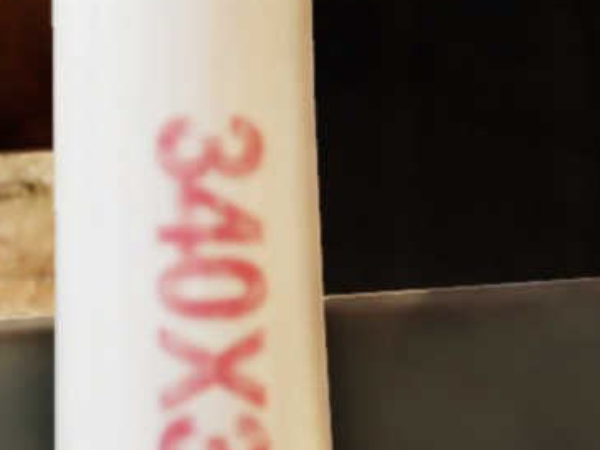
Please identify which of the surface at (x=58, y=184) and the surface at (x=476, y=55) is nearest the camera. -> The surface at (x=58, y=184).
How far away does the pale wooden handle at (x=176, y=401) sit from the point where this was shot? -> 15.1 cm.
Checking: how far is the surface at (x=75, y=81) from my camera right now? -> 15.6 cm.
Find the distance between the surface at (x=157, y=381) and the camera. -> 15.1 cm.
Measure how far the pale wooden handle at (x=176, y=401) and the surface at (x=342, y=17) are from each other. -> 26.8 cm.
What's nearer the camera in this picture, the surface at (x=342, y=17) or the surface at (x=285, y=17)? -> The surface at (x=285, y=17).
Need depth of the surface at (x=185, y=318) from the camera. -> 15.2 cm.
